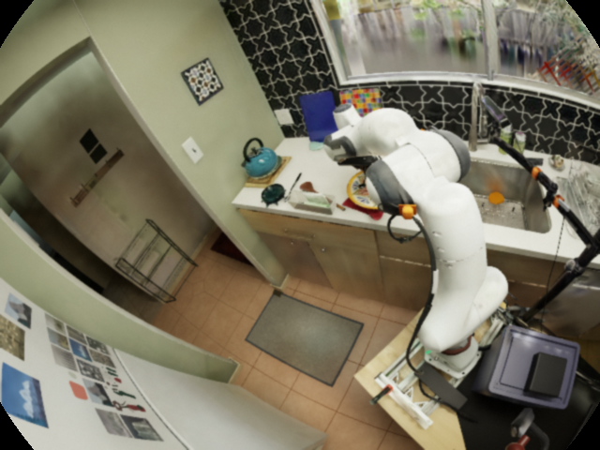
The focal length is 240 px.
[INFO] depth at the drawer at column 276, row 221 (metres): 1.28
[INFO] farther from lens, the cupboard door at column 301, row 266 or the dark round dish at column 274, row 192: cupboard door
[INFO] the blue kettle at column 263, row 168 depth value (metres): 1.28
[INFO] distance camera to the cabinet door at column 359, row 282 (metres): 1.43
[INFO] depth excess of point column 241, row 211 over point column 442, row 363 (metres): 0.77
